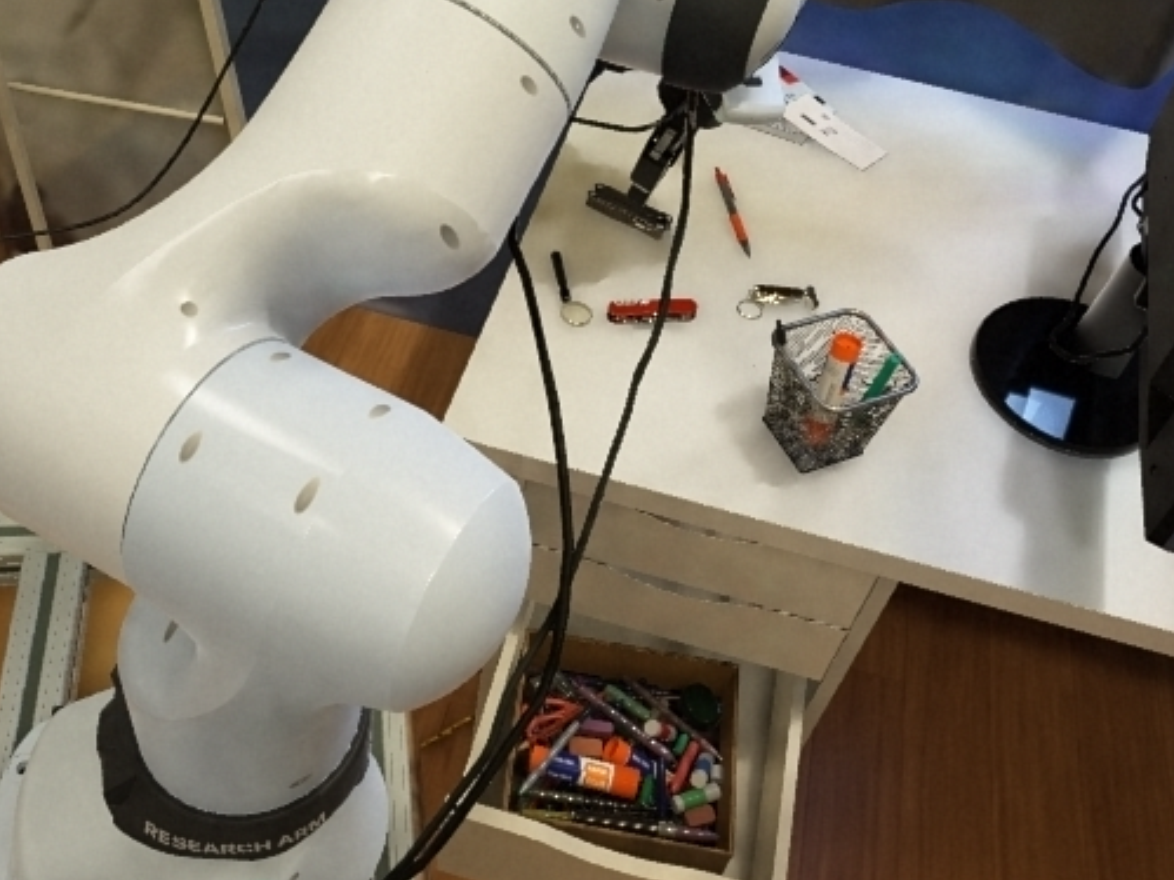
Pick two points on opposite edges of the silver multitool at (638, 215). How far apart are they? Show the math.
True span: about 9.6 cm
Opposite edges: (588, 191), (669, 230)
Span in pixels = sqrt((669 - 588)^2 + (230 - 191)^2) = 90 px
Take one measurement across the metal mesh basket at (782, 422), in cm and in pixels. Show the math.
True span: about 13.3 cm
Opposite edges: (768, 428), (890, 341)
Span in pixels = sqrt((890 - 768)^2 + (428 - 341)^2) = 150 px
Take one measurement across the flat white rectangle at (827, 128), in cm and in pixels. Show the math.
True span: about 12.9 cm
Opposite edges: (790, 101), (875, 164)
Span in pixels = sqrt((875 - 790)^2 + (164 - 101)^2) = 106 px
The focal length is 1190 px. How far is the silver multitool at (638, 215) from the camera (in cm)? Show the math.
Depth = focal length * true span / span in pixels = 1190 * 9.6 / 90 = 126.9 cm
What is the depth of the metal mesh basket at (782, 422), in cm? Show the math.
Depth = focal length * true span / span in pixels = 1190 * 13.3 / 150 = 105.5 cm
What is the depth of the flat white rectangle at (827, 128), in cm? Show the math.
Depth = focal length * true span / span in pixels = 1190 * 12.9 / 106 = 144.8 cm
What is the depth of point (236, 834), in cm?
56.6
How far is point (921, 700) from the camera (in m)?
1.715
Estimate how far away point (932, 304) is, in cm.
123.2
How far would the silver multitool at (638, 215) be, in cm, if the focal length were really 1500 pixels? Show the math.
Depth = focal length * true span / span in pixels = 1500 * 9.6 / 90 = 160.0 cm
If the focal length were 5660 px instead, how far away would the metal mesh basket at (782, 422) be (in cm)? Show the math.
Depth = focal length * true span / span in pixels = 5660 * 13.3 / 150 = 501.9 cm
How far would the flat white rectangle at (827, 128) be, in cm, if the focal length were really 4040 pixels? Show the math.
Depth = focal length * true span / span in pixels = 4040 * 12.9 / 106 = 491.7 cm
